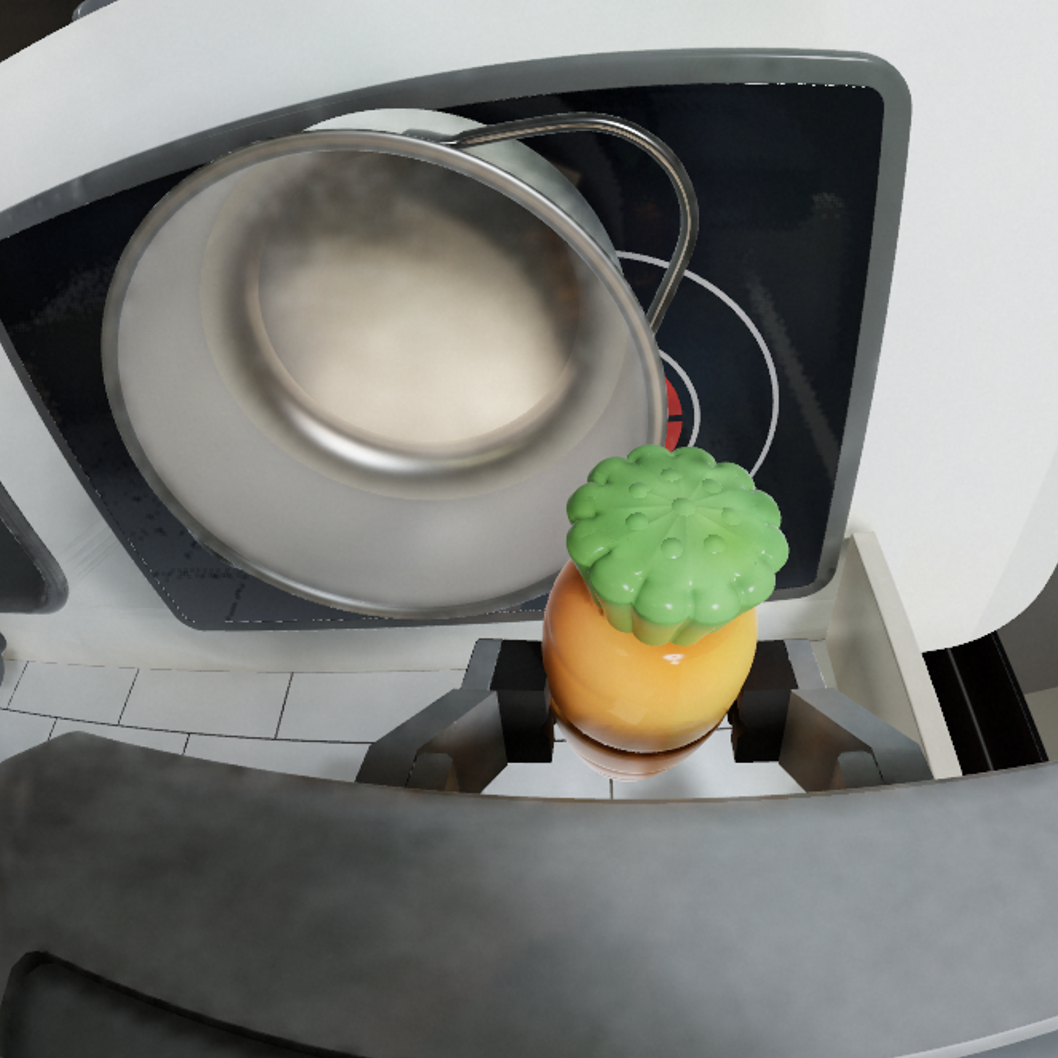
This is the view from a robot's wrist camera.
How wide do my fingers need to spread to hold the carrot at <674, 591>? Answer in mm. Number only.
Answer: 34
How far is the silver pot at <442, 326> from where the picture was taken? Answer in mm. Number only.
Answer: 172
